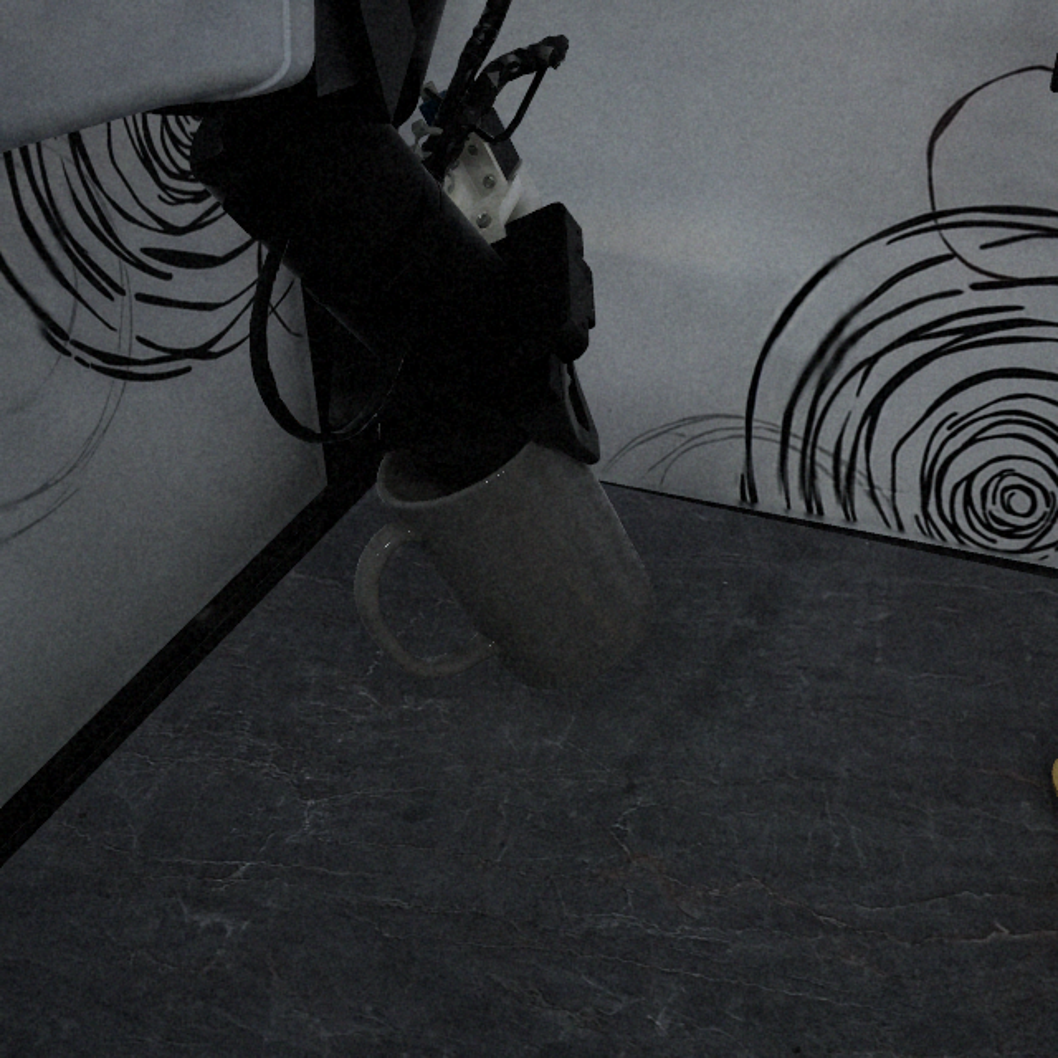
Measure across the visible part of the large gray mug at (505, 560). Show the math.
Actual size: about 11.5 cm
Edges: (360, 616), (618, 517)
Size in the image = sqrt((618 - 360)^2 + (616 - 517)^2) = 276 px
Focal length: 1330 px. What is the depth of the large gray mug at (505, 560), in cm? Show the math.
Distance from the camera = focal length * actual size / size in the image = 1330 * 11.5 / 276 = 55.4 cm
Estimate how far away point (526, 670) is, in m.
0.571
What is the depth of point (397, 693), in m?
0.680
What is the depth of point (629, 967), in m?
0.539
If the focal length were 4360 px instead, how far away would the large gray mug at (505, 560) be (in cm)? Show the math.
Distance from the camera = focal length * actual size / size in the image = 4360 * 11.5 / 276 = 181.7 cm
